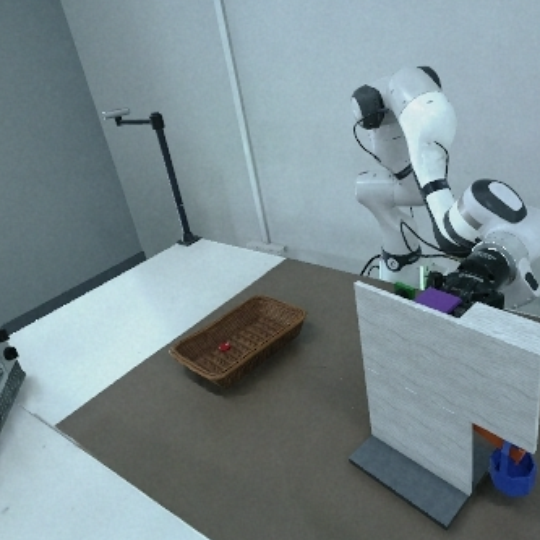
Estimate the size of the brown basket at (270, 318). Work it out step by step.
Real size ≈ 29.3 cm
Opposite edges: (194, 371), (294, 305)
Size in pixels = √((294 − 194)² + (371 − 305)²) = 120 px
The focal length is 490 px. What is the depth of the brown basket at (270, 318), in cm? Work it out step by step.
Depth = focal length × real size / size in pixels = 490 × 29.3 / 120 = 119.6 cm
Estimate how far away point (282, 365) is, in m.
1.14
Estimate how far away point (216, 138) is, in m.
2.49
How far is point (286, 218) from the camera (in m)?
2.45
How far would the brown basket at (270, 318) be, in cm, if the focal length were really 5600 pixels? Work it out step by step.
Depth = focal length × real size / size in pixels = 5600 × 29.3 / 120 = 1367.3 cm
